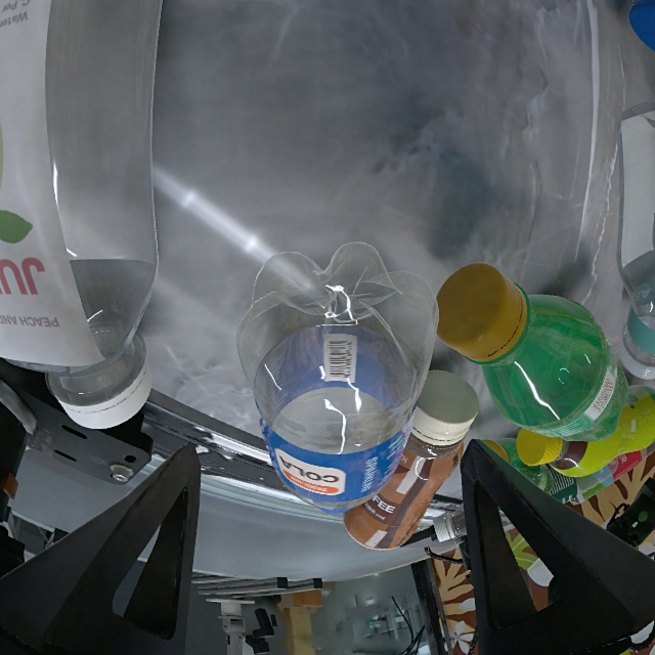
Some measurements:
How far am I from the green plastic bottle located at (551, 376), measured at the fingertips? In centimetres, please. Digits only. 8.1
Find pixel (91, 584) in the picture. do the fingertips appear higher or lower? higher
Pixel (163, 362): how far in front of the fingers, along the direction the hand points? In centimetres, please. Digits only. 5.1
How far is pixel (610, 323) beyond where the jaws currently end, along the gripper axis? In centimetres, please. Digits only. 7.9
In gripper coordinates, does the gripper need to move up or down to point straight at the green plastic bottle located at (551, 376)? up
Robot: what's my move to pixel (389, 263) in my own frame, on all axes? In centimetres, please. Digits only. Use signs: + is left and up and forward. -2.3, 4.5, 5.3
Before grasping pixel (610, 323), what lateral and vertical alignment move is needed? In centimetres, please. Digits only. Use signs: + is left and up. -19.0, 0.4
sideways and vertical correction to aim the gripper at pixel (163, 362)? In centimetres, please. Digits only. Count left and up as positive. 7.7, 0.1
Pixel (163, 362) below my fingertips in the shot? no
